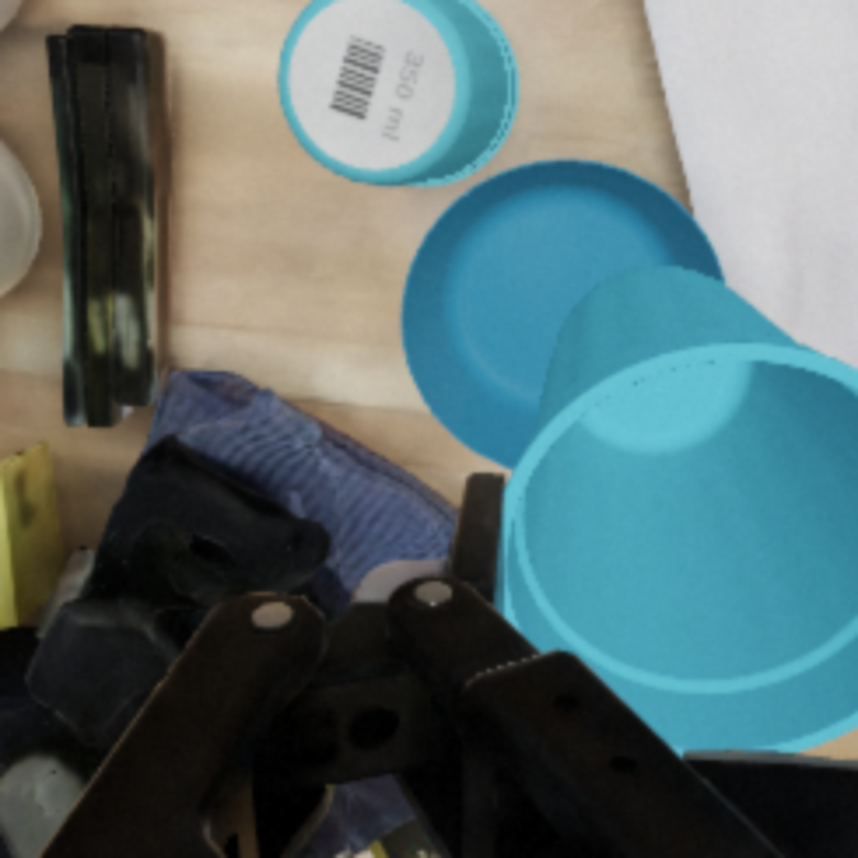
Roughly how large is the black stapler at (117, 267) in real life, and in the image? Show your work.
Actual span: about 15.8 cm
Opposite edges: (106, 24), (125, 419)
Span in pixels = sqrt((125 - 106)^2 + (419 - 24)^2) = 395 px
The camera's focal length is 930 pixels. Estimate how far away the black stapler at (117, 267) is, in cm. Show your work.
Distance = focal length * actual span / span in pixels = 930 * 15.8 / 395 = 37.2 cm
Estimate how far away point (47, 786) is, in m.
0.344
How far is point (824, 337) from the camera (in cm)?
38.2
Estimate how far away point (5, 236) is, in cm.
35.3
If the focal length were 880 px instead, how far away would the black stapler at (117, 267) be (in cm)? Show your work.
Distance = focal length * actual span / span in pixels = 880 * 15.8 / 395 = 35.2 cm
